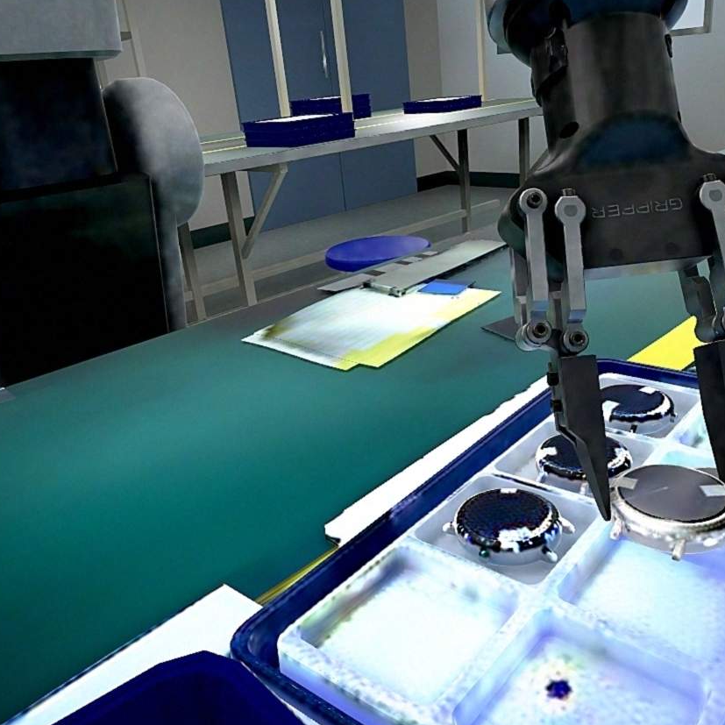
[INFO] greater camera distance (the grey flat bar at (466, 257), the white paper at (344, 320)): grey flat bar
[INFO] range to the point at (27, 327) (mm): 617
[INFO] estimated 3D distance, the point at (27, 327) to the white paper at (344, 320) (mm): 269
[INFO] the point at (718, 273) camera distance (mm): 248
